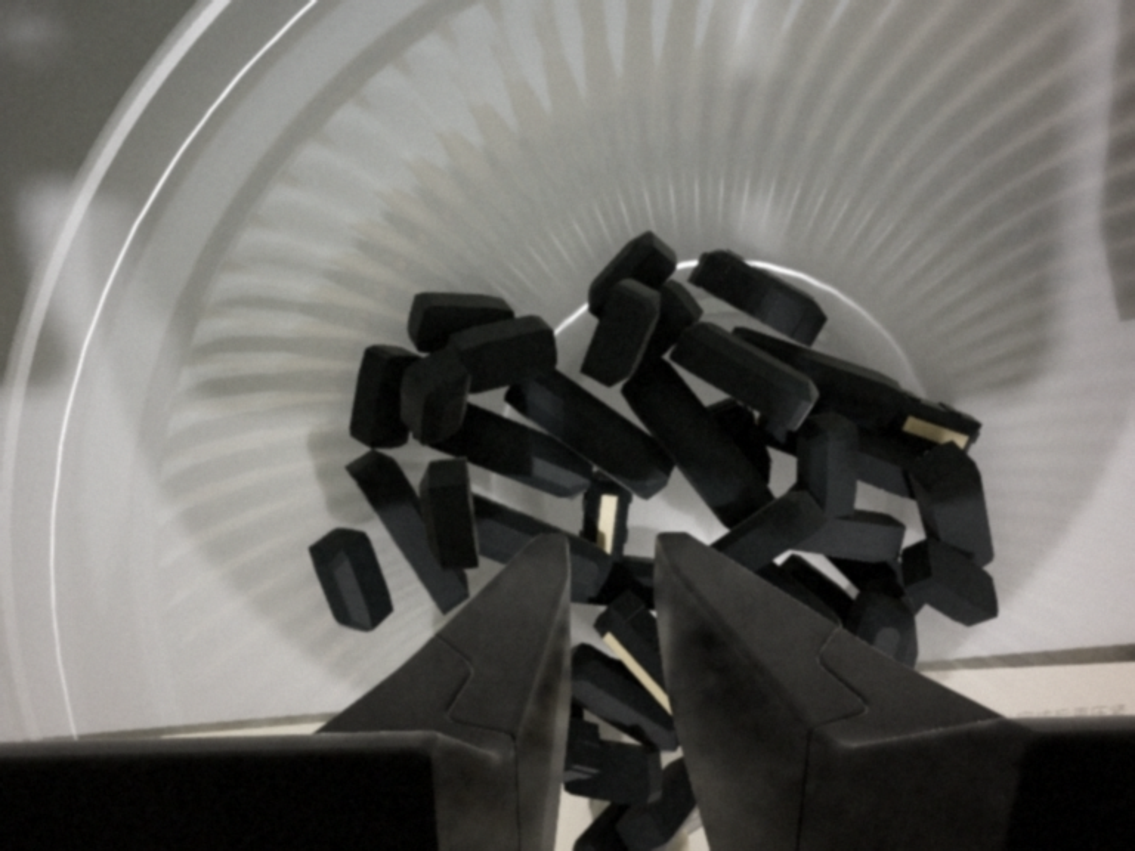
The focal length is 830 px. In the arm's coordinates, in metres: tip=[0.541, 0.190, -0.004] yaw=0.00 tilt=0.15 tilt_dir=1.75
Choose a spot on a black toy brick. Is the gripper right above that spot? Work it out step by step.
Black toy brick: at (563, 448)
Going straight down, the gripper lands at: (604, 518)
Offset right in the picture: about -0.006 m
Offset up in the picture: about 0.012 m
Picture right, in the arm's axes = (cos(yaw), sin(yaw)) = (cos(0.00), sin(0.00)) = (1.000, 0.000)
Picture up, in the arm's axes = (-sin(yaw), cos(yaw)) = (0.000, 1.000)
Move = offset right * picture right + offset up * picture up = -0.006 * (1.000, 0.000) + 0.012 * (0.000, 1.000) = (-0.006, 0.012) m
Target = tip + move = (0.541, 0.190) + (-0.006, 0.012) = (0.535, 0.202) m
Distance to move = sqrt((-0.006)^2 + 0.012^2) = 0.013 m
Lined up (within 0.02 m)? 0.013 < 0.02, so yes
